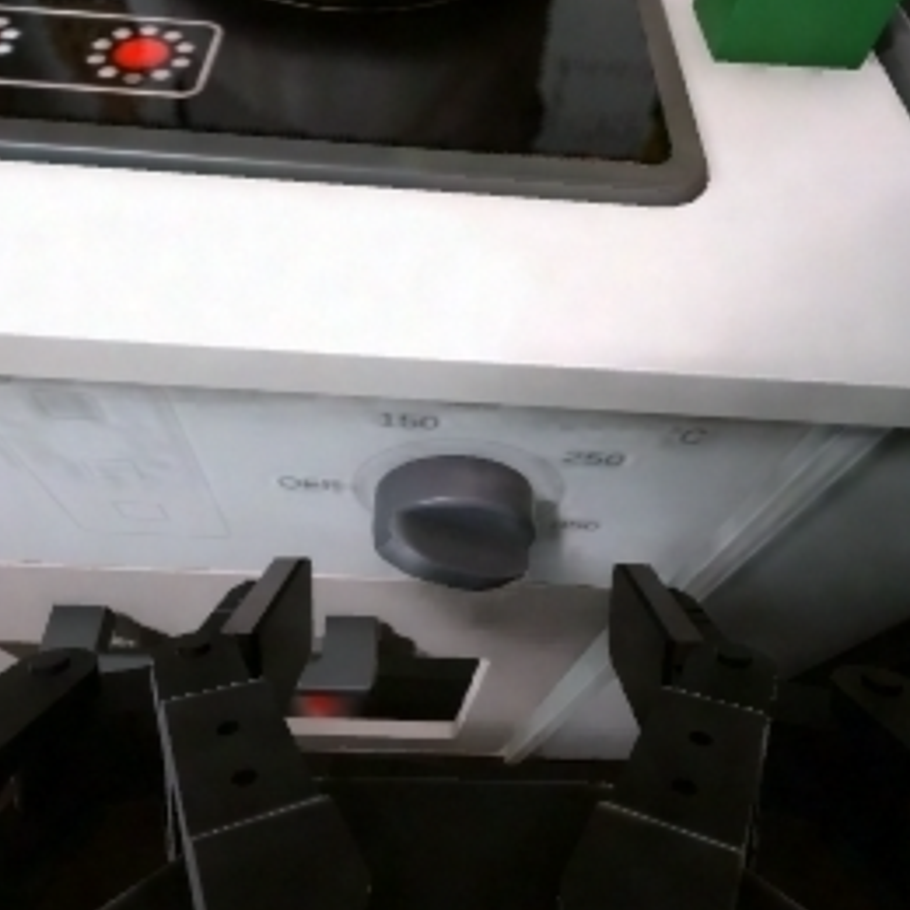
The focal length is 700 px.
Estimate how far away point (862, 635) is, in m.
0.27
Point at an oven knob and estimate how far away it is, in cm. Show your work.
Position in the image: (453, 526)
Opposite edges: (371, 523), (534, 523)
Apparent size = 534 − 371 = 163 px
Actual size ≈ 3.7 cm
Depth = focal length × actual size ÷ apparent size = 700 × 3.7 ÷ 163 = 15.9 cm
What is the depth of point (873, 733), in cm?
9.0
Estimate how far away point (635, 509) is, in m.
0.18
